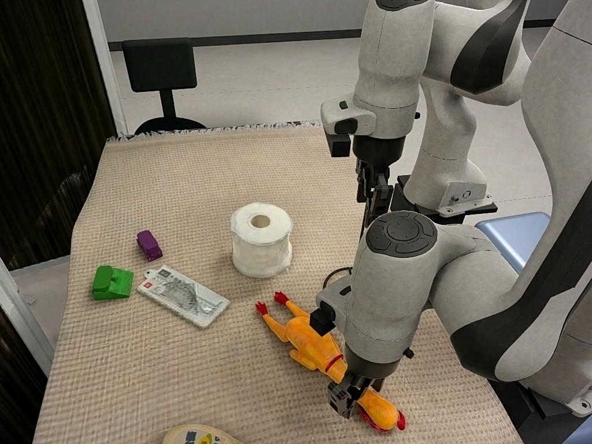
Are the camera and the white paper towel roll @ x=273, y=248 separated by more than 60 centimetres?
Answer: Yes.
What's the as-the-crow-flies distance from the white paper towel roll @ x=273, y=248 to the green toy block @ x=111, y=280? In cm, please.
Answer: Around 33 centimetres.
Estimate depth: the surface at x=477, y=169. In cm, please.
Answer: Around 107 centimetres.
Which of the chair @ x=144, y=65 or the purple toy block @ x=151, y=251 is the shorter distance from the camera?
Answer: The purple toy block.
From the camera's point of view, is the green toy block @ x=111, y=280 more than 40 centimetres away?
Answer: Yes.
Which of the surface at x=65, y=250 or the orange rubber chicken @ x=308, y=339 is the shorter distance from the camera?
Answer: The orange rubber chicken @ x=308, y=339.
What is the depth value of the surface at x=43, y=125? In cm, please.
Answer: Around 145 centimetres.
In this picture, how far from the camera is the surface at x=456, y=155? In cm, please.
Answer: Around 99 centimetres.
